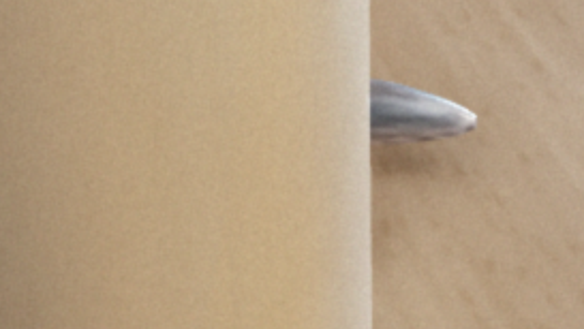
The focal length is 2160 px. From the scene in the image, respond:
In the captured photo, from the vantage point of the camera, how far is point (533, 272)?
0.908ft

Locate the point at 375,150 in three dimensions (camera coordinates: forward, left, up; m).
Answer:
(0.306, -0.012, 0.002)

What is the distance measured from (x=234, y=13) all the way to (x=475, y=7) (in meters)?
0.17

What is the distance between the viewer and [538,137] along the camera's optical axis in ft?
1.00

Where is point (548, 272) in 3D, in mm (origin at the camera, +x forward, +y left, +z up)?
(277, -33, -14)

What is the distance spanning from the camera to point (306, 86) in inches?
7.53

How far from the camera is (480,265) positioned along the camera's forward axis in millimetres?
279

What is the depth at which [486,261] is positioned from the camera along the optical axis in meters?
0.28

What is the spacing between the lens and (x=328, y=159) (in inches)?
7.82

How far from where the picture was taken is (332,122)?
0.649 feet

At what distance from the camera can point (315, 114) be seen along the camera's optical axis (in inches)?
7.64

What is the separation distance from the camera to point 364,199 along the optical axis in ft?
0.70

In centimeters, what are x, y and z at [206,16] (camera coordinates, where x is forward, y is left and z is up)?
(17.8, 0.7, 1.2)
